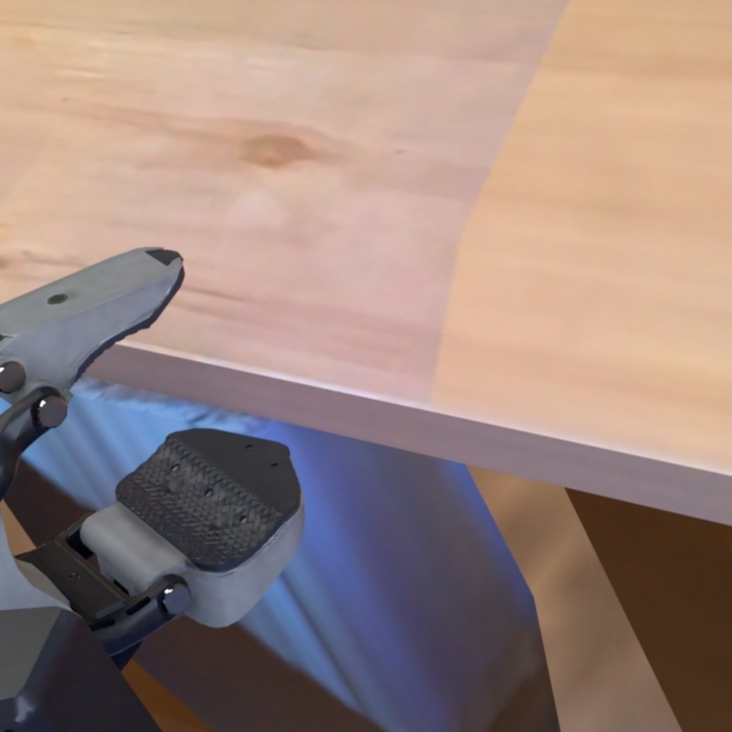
Comparing point (x=60, y=94) and point (x=675, y=138), the more distant object is point (x=60, y=94).
Between point (x=123, y=129) and point (x=208, y=328), the nearer to the camera turns out to be point (x=208, y=328).
Along the camera's viewing axis, point (x=359, y=451) is 68.0 centimeters out.
In this image, the depth of point (x=97, y=394) is roughly 69.9 centimeters.
The real-world distance between point (x=81, y=397) and point (x=97, y=394) is approximately 0.6 centimeters.
From where the picture was taken, point (x=81, y=397) is about 70.1 centimeters away.
